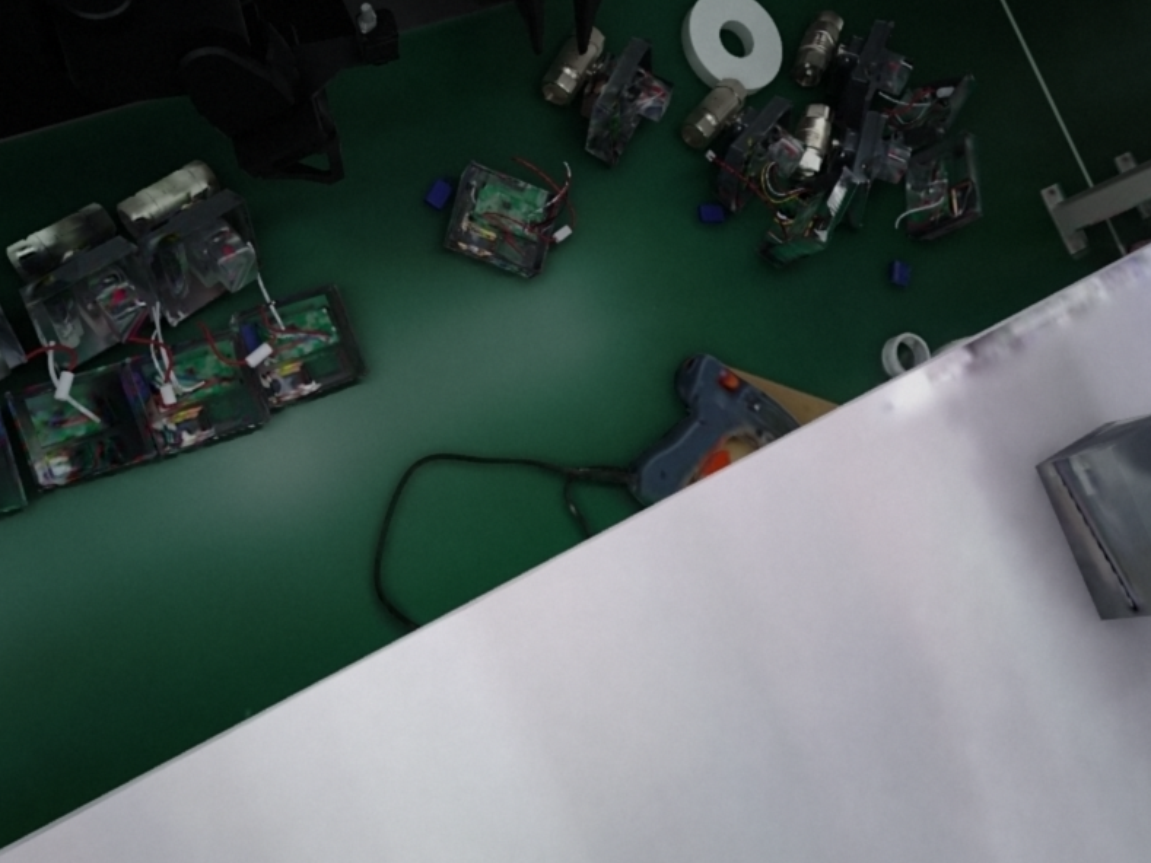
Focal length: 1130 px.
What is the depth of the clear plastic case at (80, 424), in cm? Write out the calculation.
True size ≈ 9.0 cm
Endpoints: (22, 442), (140, 406)
Apparent size = √((140 - 22)² + (442 - 406)²) = 123 px
Depth = focal length × true size / apparent size = 1130 × 9.0 / 123 = 82.7 cm
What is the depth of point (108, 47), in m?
0.678
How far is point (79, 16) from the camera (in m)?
0.665
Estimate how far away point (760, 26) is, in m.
1.189
